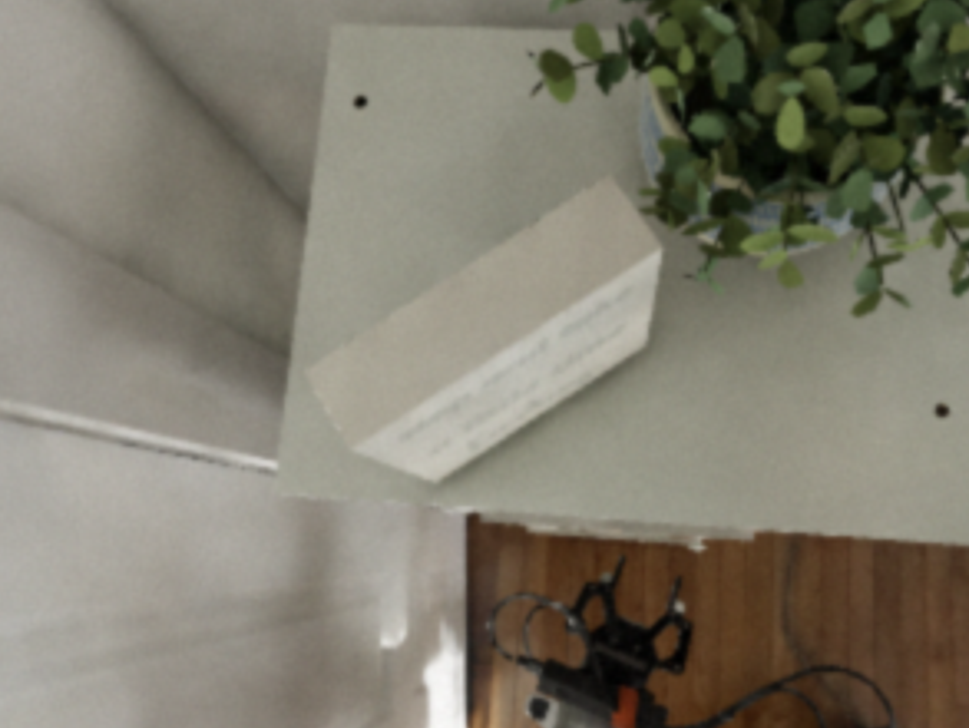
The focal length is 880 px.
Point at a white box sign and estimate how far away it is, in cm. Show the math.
Pixel: (590, 296)
Endpoints: (347, 441), (657, 241)
Span in the image = √((657 - 347)² + (441 - 241)²) = 369 px
True span ≈ 14.6 cm
Depth = focal length × true span / span in the image = 880 × 14.6 / 369 = 34.8 cm
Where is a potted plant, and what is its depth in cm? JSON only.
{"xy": [752, 64], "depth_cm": 35.3}
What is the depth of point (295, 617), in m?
0.99
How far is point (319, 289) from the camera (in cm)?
54.1
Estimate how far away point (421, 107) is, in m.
0.56
